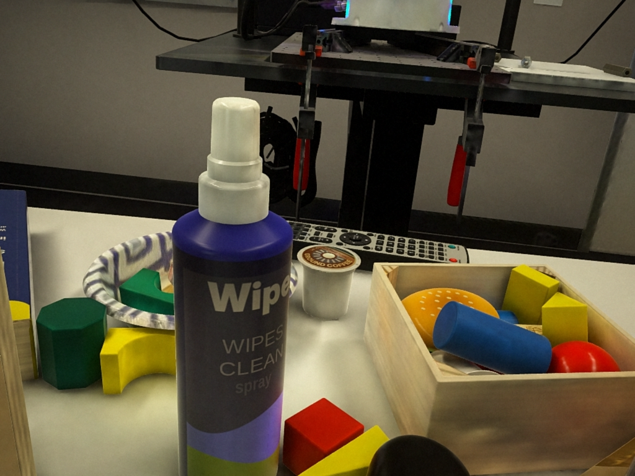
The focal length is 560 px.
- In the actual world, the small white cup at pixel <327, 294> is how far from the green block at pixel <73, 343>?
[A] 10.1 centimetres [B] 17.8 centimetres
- [B] 17.8 centimetres
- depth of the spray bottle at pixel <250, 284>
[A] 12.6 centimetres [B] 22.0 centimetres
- [B] 22.0 centimetres
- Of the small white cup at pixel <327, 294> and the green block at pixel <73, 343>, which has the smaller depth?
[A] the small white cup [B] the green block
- [B] the green block
